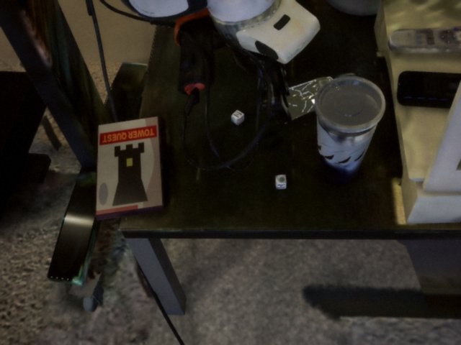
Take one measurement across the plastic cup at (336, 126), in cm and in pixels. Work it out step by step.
Real size: about 8.0 cm
Edges: (317, 118), (370, 141)
Size in the image = sqrt((370 - 317)^2 + (141 - 118)^2) = 58 px
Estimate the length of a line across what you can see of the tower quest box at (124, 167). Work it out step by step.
Real size: about 10.5 cm
Edges: (96, 169), (161, 166)
Size in the image = sqrt((161 - 96)^2 + (169 - 166)^2) = 65 px
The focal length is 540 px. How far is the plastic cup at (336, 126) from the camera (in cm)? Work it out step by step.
Depth = focal length * real size / size in the image = 540 * 8.0 / 58 = 74.5 cm
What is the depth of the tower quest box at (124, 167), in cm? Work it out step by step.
Depth = focal length * real size / size in the image = 540 * 10.5 / 65 = 87.2 cm
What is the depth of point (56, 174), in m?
1.38
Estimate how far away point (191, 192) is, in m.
0.84
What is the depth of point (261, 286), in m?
1.15
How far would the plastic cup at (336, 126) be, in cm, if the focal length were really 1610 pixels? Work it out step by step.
Depth = focal length * real size / size in the image = 1610 * 8.0 / 58 = 222.1 cm
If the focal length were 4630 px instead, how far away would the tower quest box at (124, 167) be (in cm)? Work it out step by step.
Depth = focal length * real size / size in the image = 4630 * 10.5 / 65 = 747.9 cm
